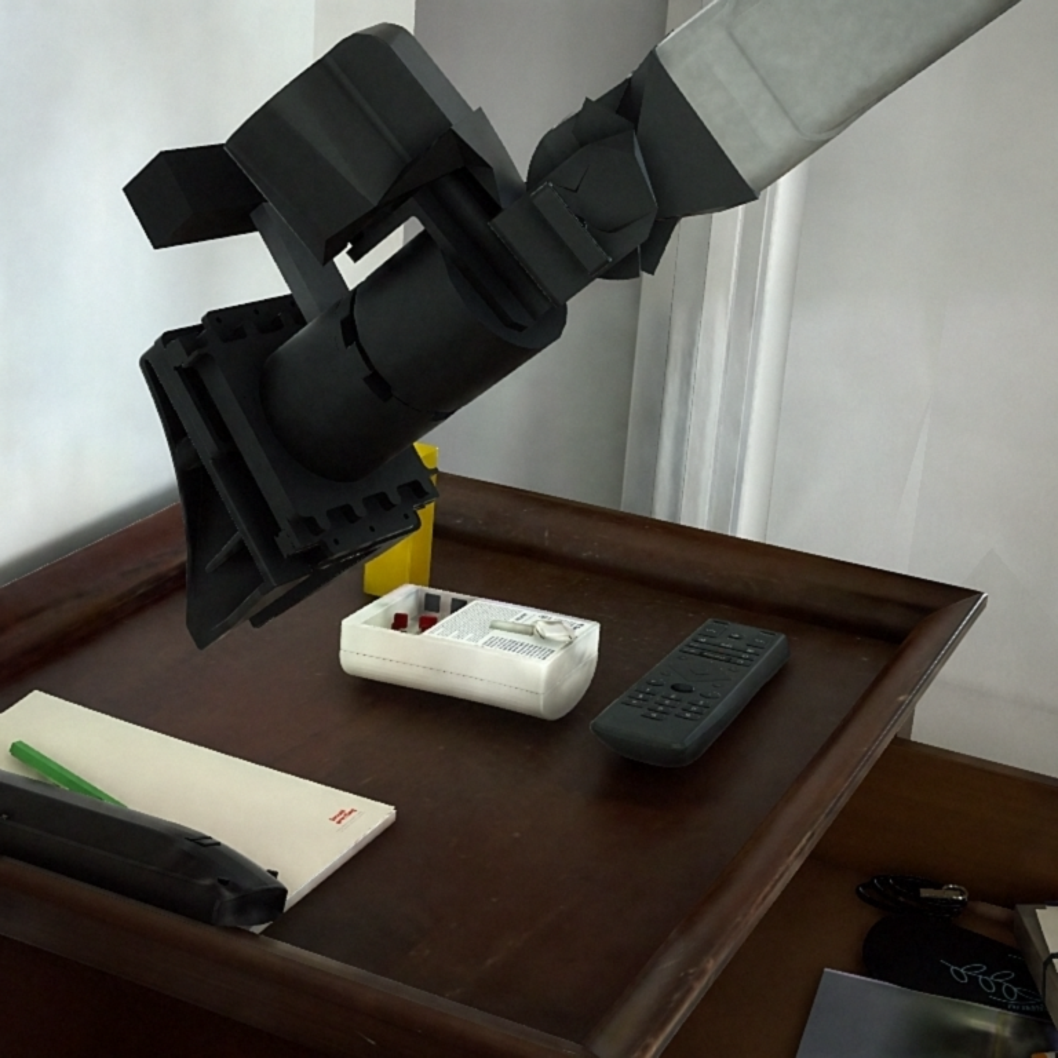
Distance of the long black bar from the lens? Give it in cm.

74.6 centimetres from the camera.

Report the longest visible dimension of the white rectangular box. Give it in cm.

My estimate is 12.3 centimetres.

